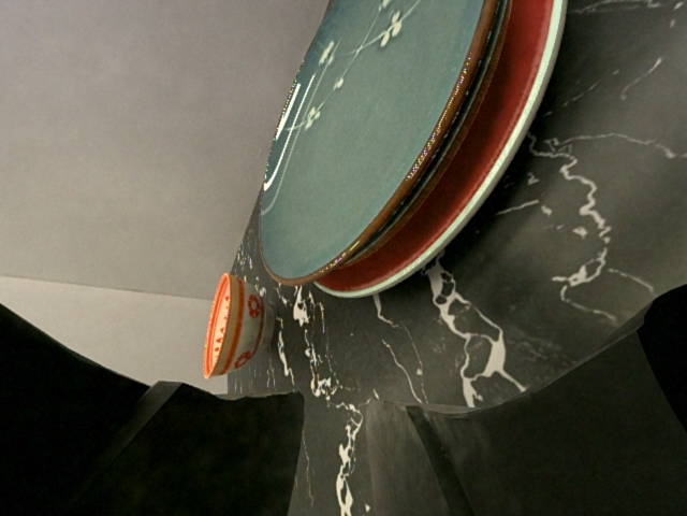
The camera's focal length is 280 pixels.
Estimate how far the orange bowl near (238, 338) lies from the dark teal plate near (339, 157) in the physical scene.
A: 0.197 metres
B: 0.113 metres
Answer:
A
the orange bowl near (238, 338) further than 0.37 metres from cam
A: No
B: Yes
Answer:
A
I need to know which of point (274, 145) and the dark teal plate near (339, 157) is farther from the camera.
A: point (274, 145)
B: the dark teal plate near (339, 157)
Answer:
A
Next, the distance between point (536, 292) and point (323, 9).
A: 1.142 metres
B: 0.525 metres
Answer:
B
Is the distance from the camera to point (317, 1) smaller than the distance from the camera to point (488, 246)?
A: Yes
B: No
Answer:
B
